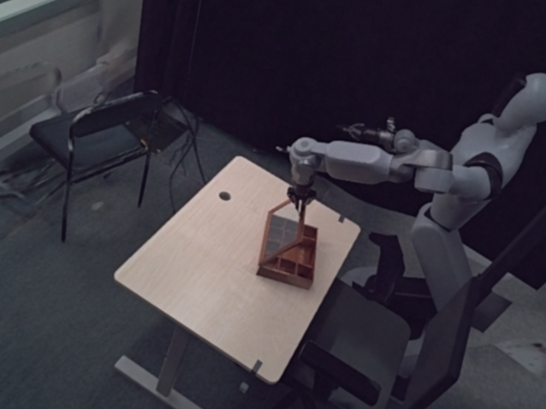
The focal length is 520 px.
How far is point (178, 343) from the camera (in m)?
1.789
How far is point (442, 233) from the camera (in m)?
1.963
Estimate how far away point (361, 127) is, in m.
2.254
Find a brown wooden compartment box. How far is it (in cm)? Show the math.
Position in the image: (297, 267)
Edges: (262, 237), (316, 247)
Span in the image = √((316 - 262)² + (247 - 237)²) = 55 px
True span ≈ 20.7 cm
Distance from the camera = focal length × true span / span in the image = 520 × 20.7 / 55 = 195.7 cm
